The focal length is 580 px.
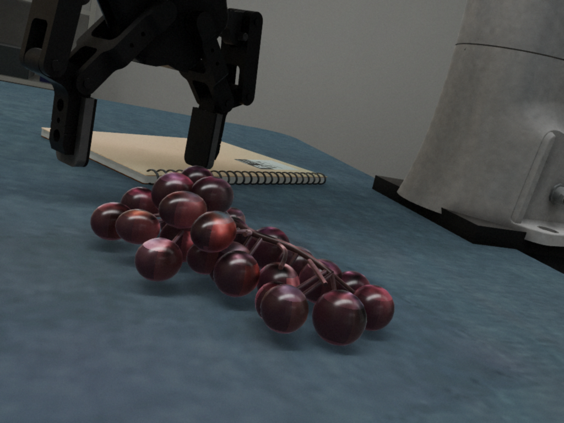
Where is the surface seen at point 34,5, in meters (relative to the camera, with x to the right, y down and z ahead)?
(-0.120, -0.100, 0.281)

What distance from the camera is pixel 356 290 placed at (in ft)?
0.756

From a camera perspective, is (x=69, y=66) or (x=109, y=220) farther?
(x=69, y=66)

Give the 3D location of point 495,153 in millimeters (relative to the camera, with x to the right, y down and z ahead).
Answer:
(171, -47, 464)

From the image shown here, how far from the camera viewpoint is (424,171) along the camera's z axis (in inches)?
19.85

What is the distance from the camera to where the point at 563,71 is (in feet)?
1.494

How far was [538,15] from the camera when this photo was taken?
1.460 feet

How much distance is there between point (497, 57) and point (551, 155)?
0.089 m

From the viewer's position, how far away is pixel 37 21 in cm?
28.3

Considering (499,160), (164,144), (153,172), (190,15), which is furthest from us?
(164,144)

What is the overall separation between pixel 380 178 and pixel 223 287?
0.383m

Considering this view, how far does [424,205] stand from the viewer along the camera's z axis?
0.491 m

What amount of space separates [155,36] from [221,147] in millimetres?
279

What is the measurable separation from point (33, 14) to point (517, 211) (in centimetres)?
36.7

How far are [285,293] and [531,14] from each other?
361 millimetres

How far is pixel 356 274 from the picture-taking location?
23.9 cm

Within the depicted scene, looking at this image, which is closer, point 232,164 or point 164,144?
point 232,164

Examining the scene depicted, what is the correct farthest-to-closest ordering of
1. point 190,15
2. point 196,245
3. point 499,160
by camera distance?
point 499,160 → point 190,15 → point 196,245

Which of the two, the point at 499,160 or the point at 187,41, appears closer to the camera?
the point at 187,41

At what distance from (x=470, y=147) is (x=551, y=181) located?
0.228 ft

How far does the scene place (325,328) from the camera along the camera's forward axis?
0.674ft

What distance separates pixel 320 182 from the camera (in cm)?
54.8

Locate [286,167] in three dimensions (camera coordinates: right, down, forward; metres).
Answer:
(0.004, -0.042, 0.553)
